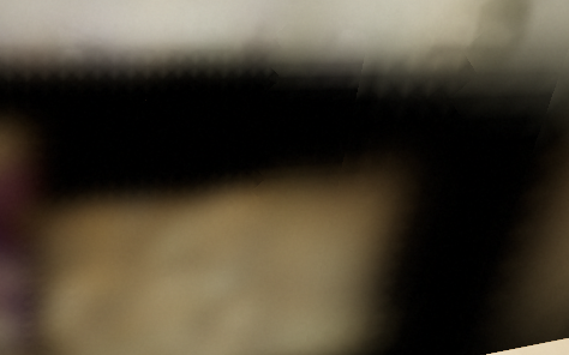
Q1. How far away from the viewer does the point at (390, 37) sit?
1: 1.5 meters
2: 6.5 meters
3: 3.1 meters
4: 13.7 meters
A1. 1: 1.5 meters

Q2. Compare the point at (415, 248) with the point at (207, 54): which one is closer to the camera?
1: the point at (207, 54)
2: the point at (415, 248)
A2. 1: the point at (207, 54)

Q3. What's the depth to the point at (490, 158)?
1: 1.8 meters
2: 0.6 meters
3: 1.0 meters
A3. 1: 1.8 meters

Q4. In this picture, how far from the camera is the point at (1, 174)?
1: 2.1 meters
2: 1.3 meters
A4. 2: 1.3 meters

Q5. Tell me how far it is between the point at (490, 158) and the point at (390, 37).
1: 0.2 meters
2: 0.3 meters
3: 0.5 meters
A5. 3: 0.5 meters

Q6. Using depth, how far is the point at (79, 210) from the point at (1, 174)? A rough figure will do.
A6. 0.2 meters

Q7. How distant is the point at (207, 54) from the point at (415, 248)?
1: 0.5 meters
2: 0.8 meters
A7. 2: 0.8 meters

